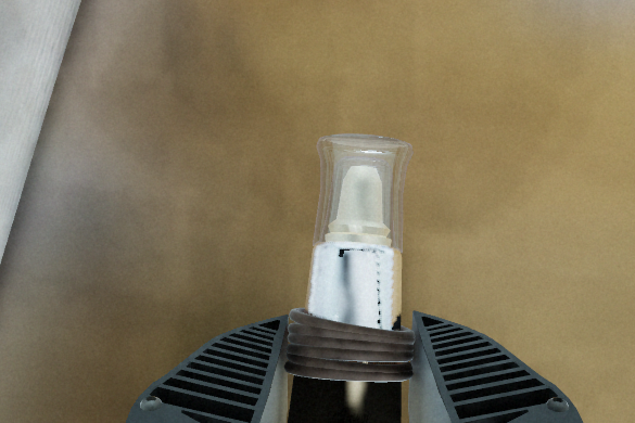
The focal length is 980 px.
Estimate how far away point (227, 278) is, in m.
0.278
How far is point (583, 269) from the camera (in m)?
0.278
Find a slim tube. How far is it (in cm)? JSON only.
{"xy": [343, 329], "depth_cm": 19.3}
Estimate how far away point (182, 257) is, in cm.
28.0
